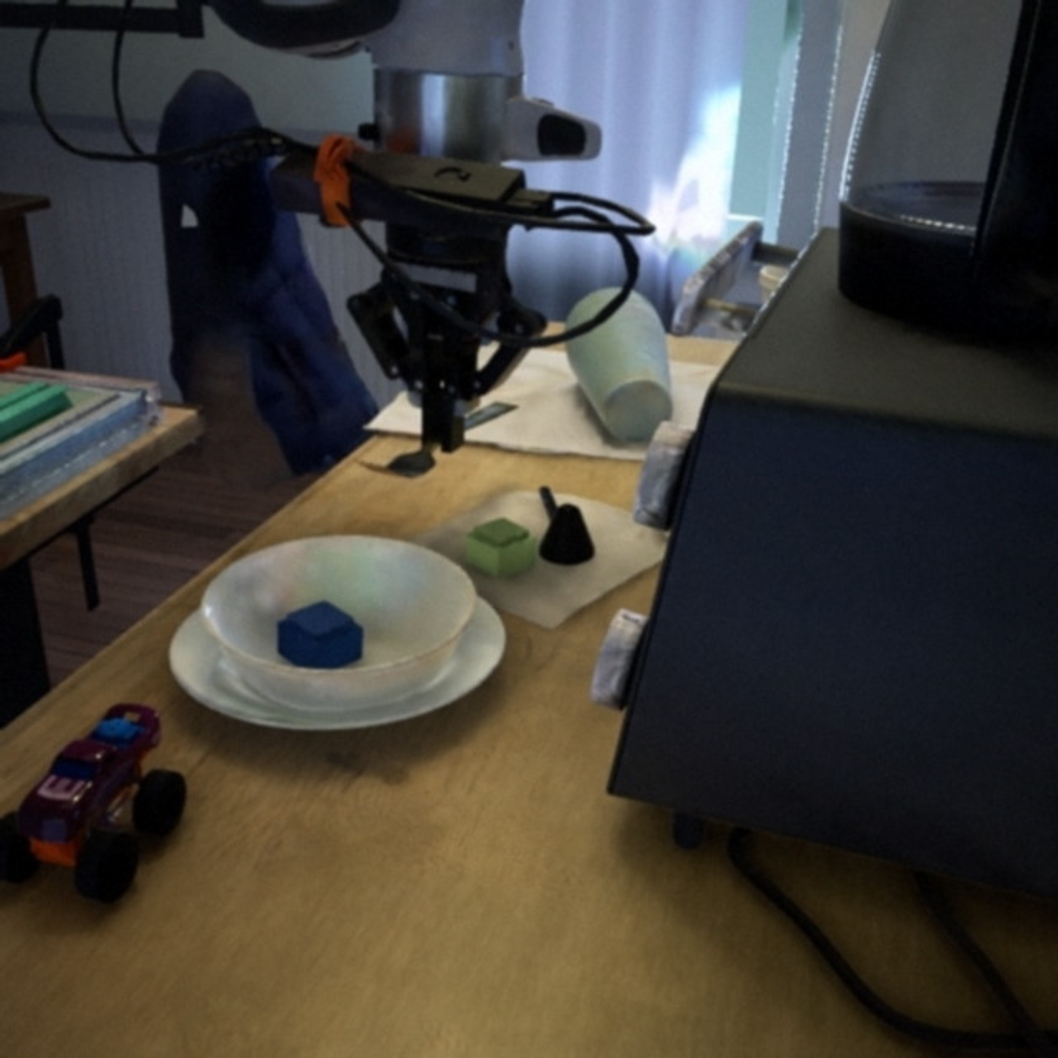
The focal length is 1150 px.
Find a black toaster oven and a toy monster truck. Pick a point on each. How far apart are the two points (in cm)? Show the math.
Black toaster oven: pixel (834, 518), depth ≈ 40.4 cm
Toy monster truck: pixel (101, 873), depth ≈ 43.8 cm
Difference in the image plane ≈ 30.2 cm
Depth difference = 43.8 - 40.4 = 3.4 cm
Straight-line distance = √(difference in the image plane² + depth difference²) = √(30.2² + 3.4²) = 30.4 cm
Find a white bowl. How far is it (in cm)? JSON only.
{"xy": [371, 579], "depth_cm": 64.3}
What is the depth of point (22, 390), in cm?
102.6
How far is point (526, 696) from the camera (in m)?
0.594
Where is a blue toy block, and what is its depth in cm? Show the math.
Location: (300, 632)
Edge pixels: (277, 634), (363, 634)
Span in pixels = 363 - 277 = 86 px
Actual span ≈ 4.4 cm
Depth = focal length · actual span / span in pixels = 1150 · 4.4 / 86 = 58.8 cm
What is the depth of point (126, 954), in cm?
42.8
